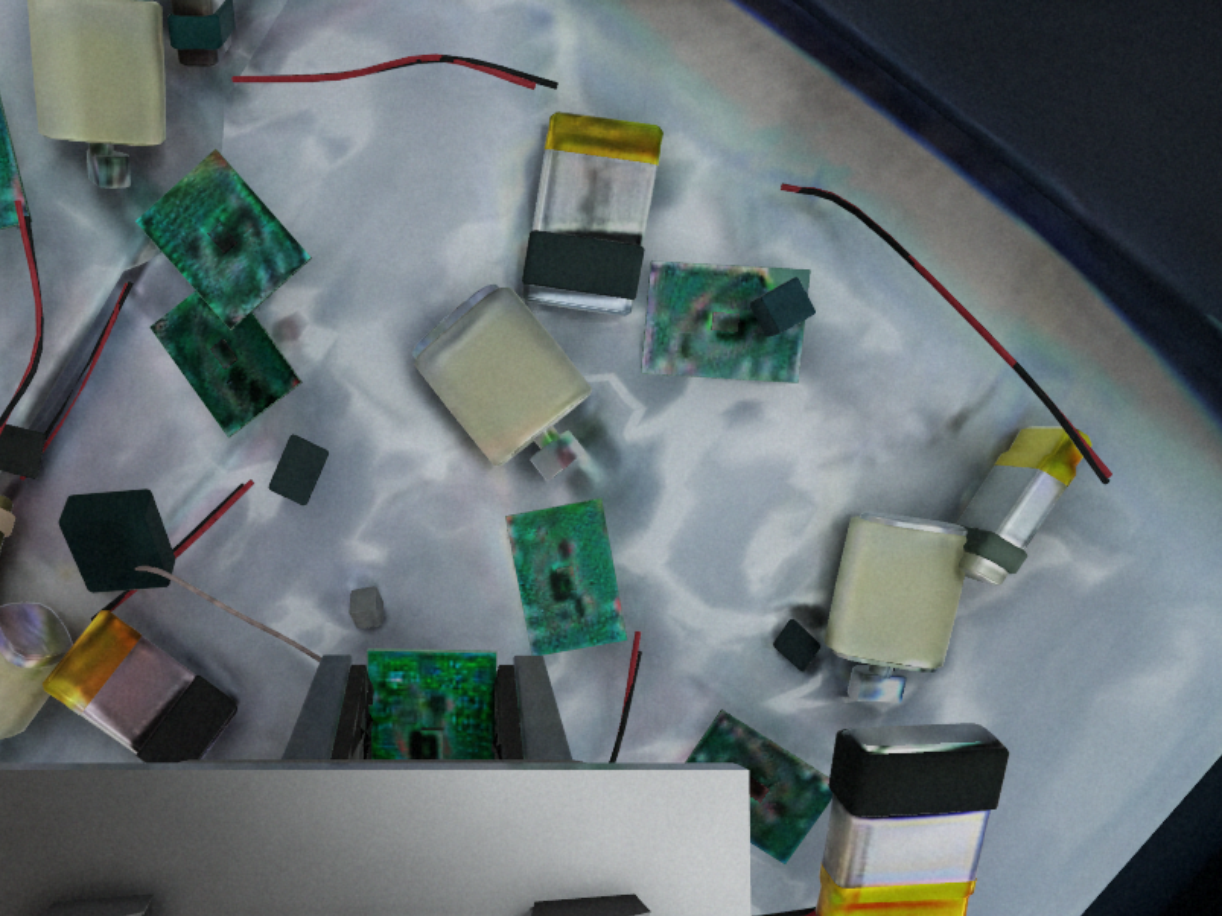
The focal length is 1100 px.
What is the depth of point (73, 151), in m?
0.197
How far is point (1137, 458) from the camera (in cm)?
19.0
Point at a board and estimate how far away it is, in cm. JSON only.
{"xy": [687, 315], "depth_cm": 18.9}
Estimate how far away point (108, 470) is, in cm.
20.5
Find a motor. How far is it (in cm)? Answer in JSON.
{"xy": [900, 627], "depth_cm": 18.5}
